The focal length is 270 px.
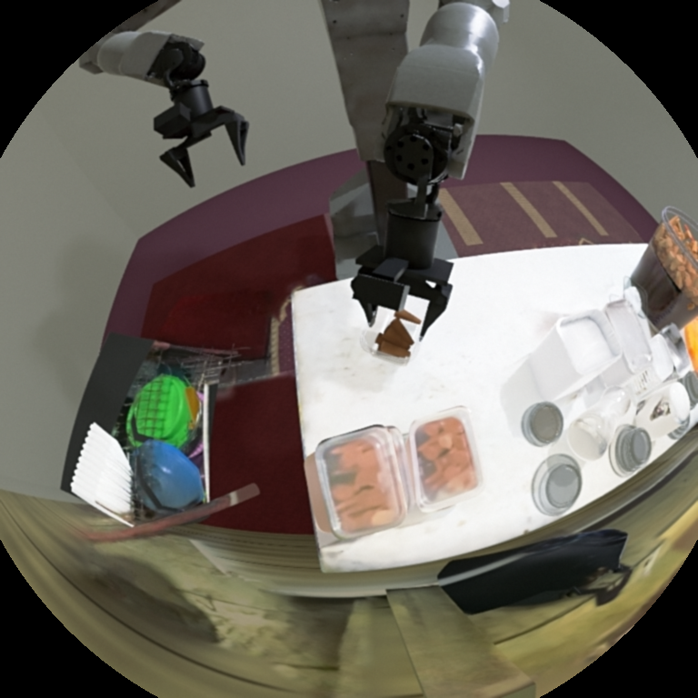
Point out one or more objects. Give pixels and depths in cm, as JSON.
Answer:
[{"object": "round plastic container", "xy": [545, 432], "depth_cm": 26.6}]

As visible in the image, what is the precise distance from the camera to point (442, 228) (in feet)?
3.542

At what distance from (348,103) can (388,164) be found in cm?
54.5

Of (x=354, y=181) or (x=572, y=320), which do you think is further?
(x=354, y=181)

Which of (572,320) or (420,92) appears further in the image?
(572,320)

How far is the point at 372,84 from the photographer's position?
459 mm

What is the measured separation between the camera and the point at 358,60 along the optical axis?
1.292 feet

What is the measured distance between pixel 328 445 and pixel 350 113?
2.519ft

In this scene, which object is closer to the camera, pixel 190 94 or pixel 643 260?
pixel 190 94

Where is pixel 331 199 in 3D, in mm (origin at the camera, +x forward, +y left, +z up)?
(1127, 81, 686)

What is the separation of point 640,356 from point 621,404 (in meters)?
0.082

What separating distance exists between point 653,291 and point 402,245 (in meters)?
0.508

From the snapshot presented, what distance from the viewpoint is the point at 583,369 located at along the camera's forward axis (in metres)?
0.243

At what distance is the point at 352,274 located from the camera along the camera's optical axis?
3.423 ft

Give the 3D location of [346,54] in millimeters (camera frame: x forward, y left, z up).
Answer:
(379, 5, 697)

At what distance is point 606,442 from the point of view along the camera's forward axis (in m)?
0.209

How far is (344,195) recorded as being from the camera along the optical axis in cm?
105.7

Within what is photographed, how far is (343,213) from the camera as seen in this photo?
104.0cm
